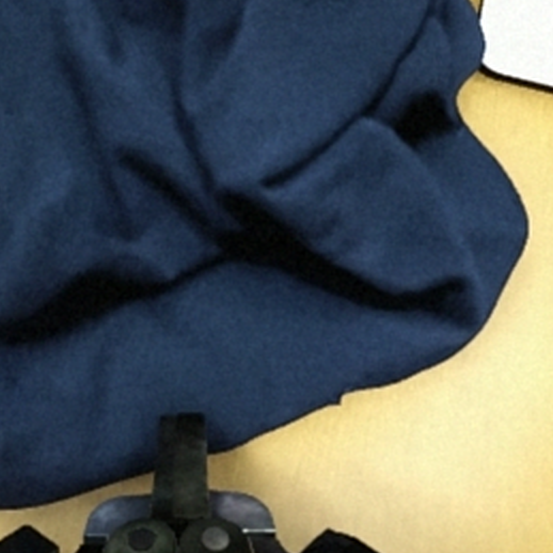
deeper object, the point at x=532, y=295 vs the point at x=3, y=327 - The point at x=532, y=295.
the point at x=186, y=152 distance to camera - 11.9 centimeters.
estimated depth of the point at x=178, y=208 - 12.9 centimeters.
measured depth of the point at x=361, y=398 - 14.7 centimeters.
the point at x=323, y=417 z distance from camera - 14.5 centimeters.
